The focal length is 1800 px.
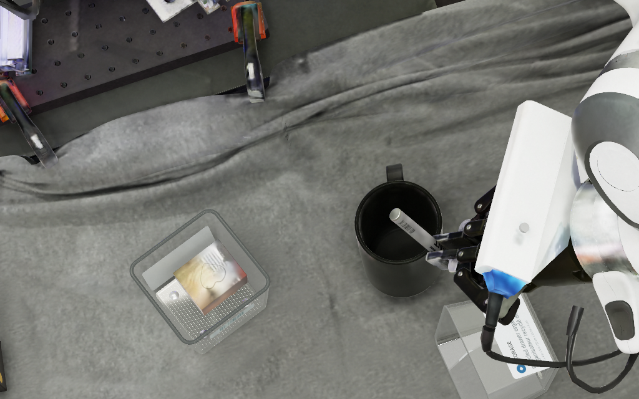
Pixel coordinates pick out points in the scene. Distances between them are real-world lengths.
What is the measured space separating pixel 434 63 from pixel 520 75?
8.7 cm

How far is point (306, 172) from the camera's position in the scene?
1783mm

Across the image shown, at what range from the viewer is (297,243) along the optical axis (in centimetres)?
175.9

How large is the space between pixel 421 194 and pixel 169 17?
353 millimetres

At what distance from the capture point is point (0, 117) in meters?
1.813

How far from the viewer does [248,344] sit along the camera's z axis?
172.6 cm

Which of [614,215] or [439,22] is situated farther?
[439,22]

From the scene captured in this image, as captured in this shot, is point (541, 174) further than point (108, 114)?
No

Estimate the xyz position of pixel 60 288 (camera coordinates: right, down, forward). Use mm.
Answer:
(-254, 88, 1762)

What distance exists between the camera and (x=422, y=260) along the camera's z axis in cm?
163.9

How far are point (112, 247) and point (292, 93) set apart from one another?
0.777 feet

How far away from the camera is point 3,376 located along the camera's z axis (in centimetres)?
172.5

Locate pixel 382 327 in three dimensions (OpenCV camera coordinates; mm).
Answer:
(61, 123, 1721)

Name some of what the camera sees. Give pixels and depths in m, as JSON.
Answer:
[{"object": "clear box", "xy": [254, 297], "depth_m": 1.660}, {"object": "small block", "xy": [211, 275], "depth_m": 1.724}]

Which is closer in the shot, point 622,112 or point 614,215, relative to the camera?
point 622,112

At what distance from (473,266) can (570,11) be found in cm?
48.9

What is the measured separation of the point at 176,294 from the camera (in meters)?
1.743

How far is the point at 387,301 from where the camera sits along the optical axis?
1730 millimetres
